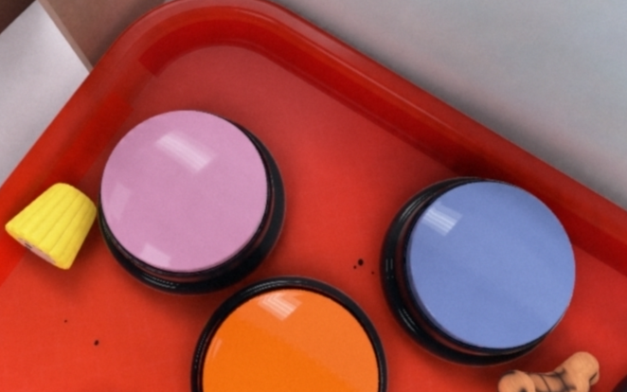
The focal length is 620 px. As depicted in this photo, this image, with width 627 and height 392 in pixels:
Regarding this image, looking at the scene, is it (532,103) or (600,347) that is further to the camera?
(600,347)

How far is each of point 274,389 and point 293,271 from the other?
0.211ft

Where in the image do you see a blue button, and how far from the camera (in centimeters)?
(459, 255), 26.0 centimeters

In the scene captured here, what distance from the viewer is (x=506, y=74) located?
10.41 inches

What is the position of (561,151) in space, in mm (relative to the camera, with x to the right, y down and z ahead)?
(116, -21, 296)

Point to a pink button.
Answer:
[201,236]

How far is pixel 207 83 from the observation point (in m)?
0.312

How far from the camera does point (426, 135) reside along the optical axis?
0.308 metres

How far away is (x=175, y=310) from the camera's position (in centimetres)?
28.6

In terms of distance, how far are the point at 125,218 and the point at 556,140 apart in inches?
7.70

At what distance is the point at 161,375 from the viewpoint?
0.915 feet

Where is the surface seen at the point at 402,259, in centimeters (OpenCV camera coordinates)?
(3.8, 2.7, 26.9)

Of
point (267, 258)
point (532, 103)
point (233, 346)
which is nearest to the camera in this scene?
point (233, 346)

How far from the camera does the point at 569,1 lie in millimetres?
208

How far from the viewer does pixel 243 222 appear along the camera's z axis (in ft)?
0.858

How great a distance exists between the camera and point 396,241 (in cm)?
28.5

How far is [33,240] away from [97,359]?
62mm

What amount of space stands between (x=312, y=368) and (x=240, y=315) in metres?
0.036

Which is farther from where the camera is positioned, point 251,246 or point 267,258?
point 267,258
